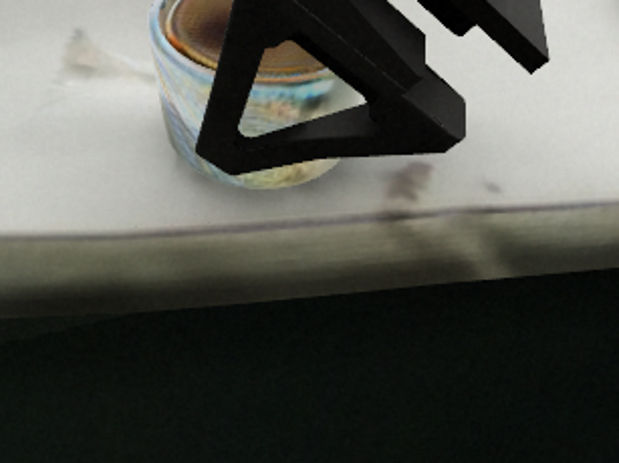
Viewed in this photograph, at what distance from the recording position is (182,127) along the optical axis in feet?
0.742

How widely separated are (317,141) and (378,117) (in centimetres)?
2.6

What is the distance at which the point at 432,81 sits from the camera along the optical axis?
182mm

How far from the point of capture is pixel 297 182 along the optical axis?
9.28 inches

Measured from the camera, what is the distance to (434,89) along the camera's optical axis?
0.180 m

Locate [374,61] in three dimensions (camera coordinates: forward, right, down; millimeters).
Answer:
(162, 15, -40)

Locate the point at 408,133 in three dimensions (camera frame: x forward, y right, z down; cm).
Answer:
(17.9, 2.5, -2.5)

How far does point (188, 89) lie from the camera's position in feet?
0.690

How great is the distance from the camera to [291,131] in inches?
8.14

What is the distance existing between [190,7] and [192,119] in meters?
0.038

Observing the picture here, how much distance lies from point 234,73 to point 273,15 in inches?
1.16

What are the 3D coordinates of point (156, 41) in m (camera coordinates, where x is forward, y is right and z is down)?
(0.212, -0.044, -0.056)

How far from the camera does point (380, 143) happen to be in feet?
0.616

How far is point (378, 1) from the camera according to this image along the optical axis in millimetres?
168

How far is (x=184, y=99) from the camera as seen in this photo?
215 millimetres
